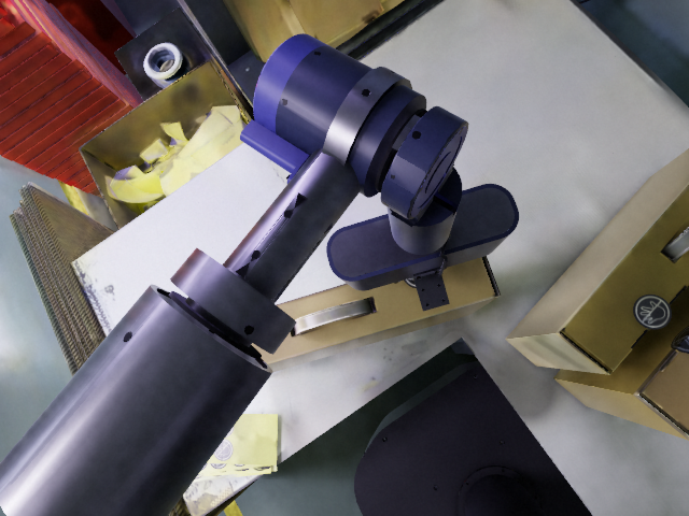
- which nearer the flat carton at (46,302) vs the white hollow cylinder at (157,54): The flat carton.
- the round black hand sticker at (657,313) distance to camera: 499mm.
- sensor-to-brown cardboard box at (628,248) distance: 535mm.
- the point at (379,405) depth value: 1522mm.
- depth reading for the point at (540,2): 936mm.
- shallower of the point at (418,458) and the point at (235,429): The point at (235,429).
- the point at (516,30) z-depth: 932mm.
